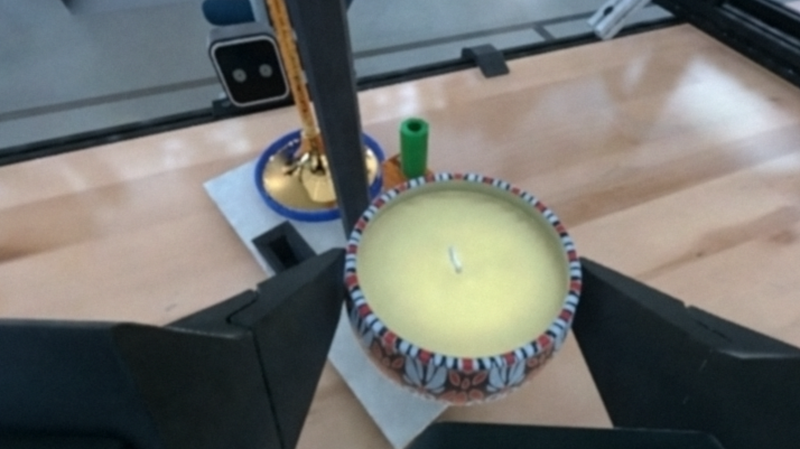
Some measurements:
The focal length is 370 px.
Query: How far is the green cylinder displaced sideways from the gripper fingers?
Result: left 0.5 inches
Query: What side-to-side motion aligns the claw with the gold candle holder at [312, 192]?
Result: left 2.9 inches
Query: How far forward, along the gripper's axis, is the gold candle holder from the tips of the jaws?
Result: 3.8 inches
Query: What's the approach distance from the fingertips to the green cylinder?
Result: 2.9 inches
